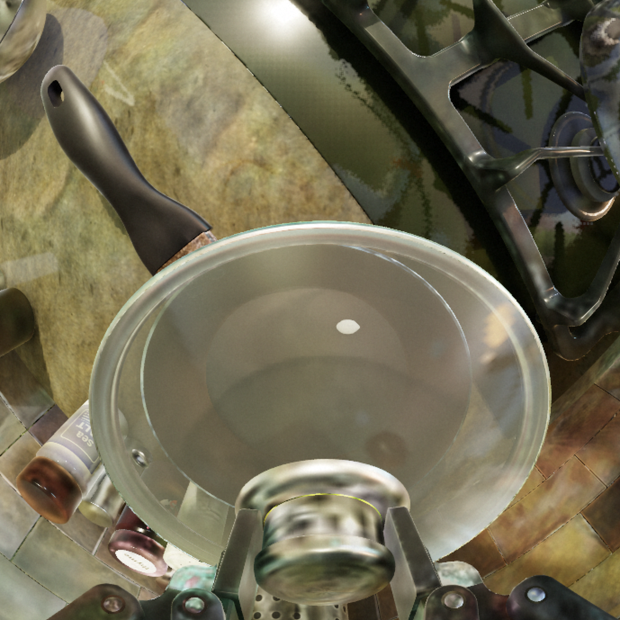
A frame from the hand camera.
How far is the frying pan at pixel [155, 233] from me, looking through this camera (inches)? 5.9 in or so.
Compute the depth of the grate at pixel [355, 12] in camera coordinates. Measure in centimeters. 12.6 cm or so.
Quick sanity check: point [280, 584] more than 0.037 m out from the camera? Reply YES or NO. YES.
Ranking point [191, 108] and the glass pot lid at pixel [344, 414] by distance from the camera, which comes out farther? Point [191, 108] is further.
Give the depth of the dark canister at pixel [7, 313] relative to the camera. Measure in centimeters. The depth is 17.4 cm.
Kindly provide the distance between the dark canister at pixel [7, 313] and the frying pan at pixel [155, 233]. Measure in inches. It's about 6.2 in.
